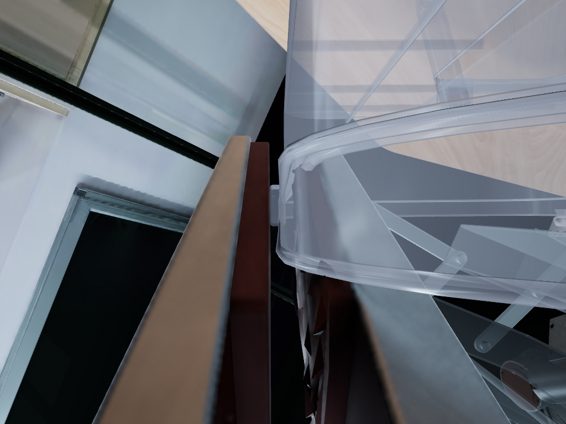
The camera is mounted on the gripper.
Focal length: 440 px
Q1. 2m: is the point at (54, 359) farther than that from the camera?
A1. Nope.

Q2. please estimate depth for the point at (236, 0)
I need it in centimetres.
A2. 39.7

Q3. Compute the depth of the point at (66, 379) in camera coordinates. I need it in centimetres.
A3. 152.2

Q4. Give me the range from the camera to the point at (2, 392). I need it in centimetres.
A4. 133.8

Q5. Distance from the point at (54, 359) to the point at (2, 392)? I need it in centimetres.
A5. 16.6

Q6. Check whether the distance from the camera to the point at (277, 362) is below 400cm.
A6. Yep.

